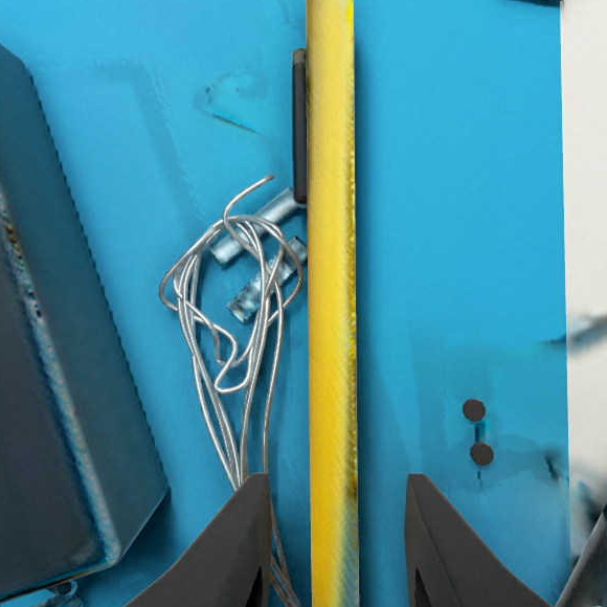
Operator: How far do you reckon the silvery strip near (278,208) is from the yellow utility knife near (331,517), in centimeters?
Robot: Close to 5.8 centimeters.
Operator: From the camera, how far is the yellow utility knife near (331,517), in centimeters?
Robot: 11.6 centimeters or so.
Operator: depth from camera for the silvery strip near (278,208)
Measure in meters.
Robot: It's about 0.130 meters away.
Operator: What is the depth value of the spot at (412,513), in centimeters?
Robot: The camera is 10.2 centimeters from the spot at (412,513).
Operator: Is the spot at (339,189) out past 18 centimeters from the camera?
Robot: No.
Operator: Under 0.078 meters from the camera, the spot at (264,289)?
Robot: No.
